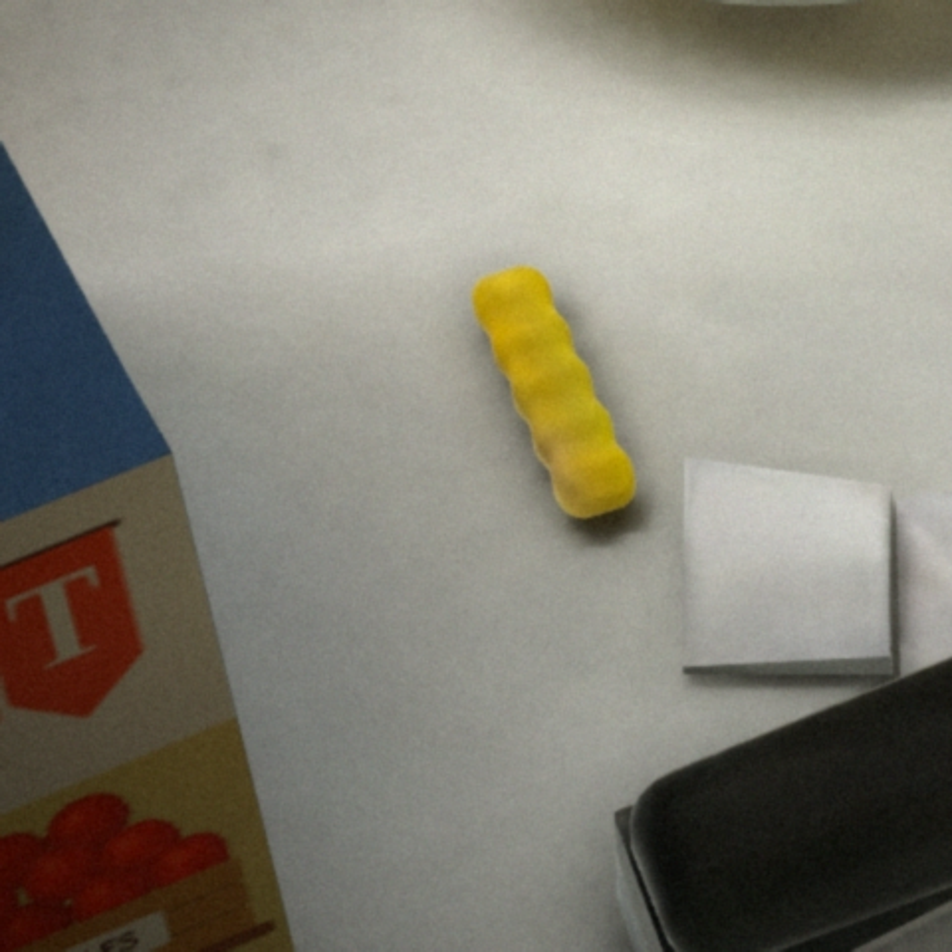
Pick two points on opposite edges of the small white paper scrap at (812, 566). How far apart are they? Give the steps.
Real size ≈ 3.3 cm
Edges: (682, 566), (890, 566)
Apparent size = 890 - 682 = 208 px
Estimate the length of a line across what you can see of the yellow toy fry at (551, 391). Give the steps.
Real size ≈ 1.3 cm
Edges: (516, 408), (590, 375)
Apparent size = √((590 - 516)² + (408 - 375)²) = 81 px
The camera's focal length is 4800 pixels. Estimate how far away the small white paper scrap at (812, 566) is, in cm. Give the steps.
Distance from the camera = focal length × real size / apparent size = 4800 × 3.3 / 208 = 76.2 cm
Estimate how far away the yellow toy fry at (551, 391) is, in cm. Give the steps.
Distance from the camera = focal length × real size / apparent size = 4800 × 1.3 / 81 = 77.0 cm
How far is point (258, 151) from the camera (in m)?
0.83
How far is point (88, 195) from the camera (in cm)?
82.8
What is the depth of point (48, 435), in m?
0.58
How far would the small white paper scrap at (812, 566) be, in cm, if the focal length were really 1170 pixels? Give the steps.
Distance from the camera = focal length × real size / apparent size = 1170 × 3.3 / 208 = 18.6 cm
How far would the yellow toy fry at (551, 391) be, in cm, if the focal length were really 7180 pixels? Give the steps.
Distance from the camera = focal length × real size / apparent size = 7180 × 1.3 / 81 = 115.2 cm
